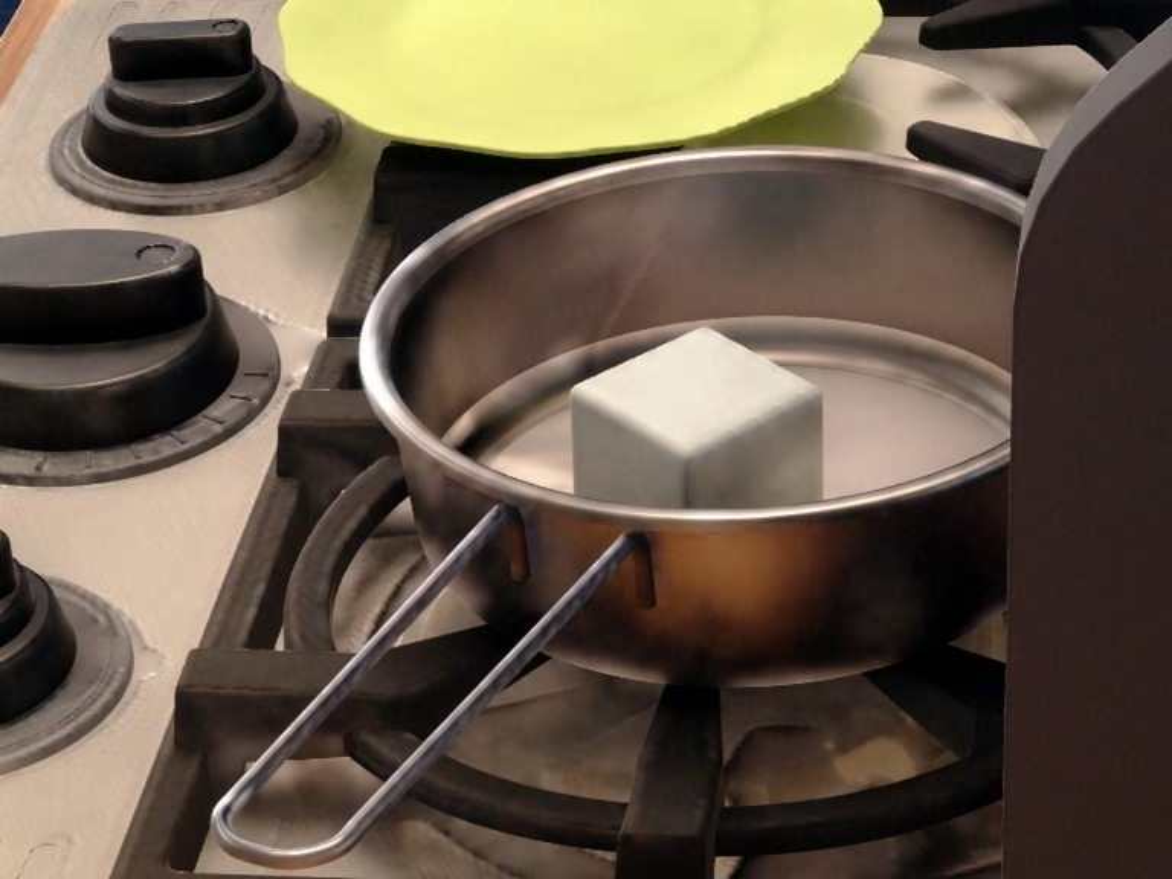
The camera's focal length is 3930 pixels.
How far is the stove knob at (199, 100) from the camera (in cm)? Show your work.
Real size ≈ 3.4 cm
Opposite edges: (87, 106), (288, 96)
Size in pixels = √((288 − 87)² + (106 − 96)²) = 201 px
Distance = focal length × real size ÷ size in pixels = 3930 × 3.4 ÷ 201 = 66.5 cm
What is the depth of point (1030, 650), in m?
0.391
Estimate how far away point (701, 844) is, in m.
0.459
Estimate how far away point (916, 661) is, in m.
0.487
